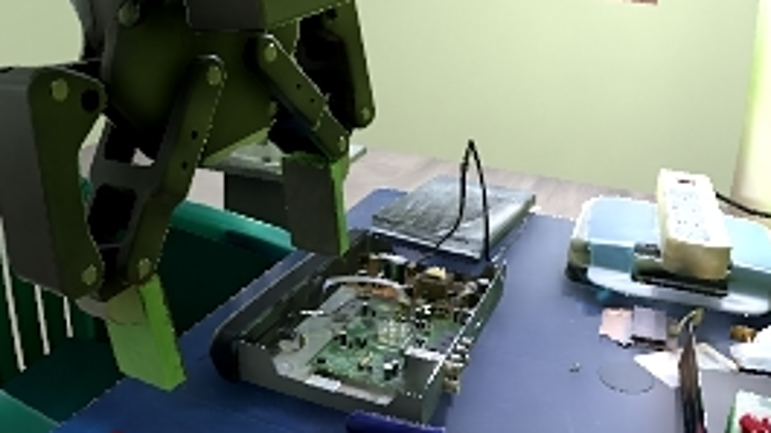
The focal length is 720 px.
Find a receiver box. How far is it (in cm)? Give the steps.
Pixel: (368, 326)
Edges: (255, 296), (473, 348)
Apparent span = √((473 - 255)² + (348 - 296)²) = 224 px
Real span ≈ 18.1 cm
Distance = focal length · real span / apparent span = 720 · 18.1 / 224 = 58.2 cm
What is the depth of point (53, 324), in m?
1.01
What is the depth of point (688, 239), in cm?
62.5
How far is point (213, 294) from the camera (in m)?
0.98
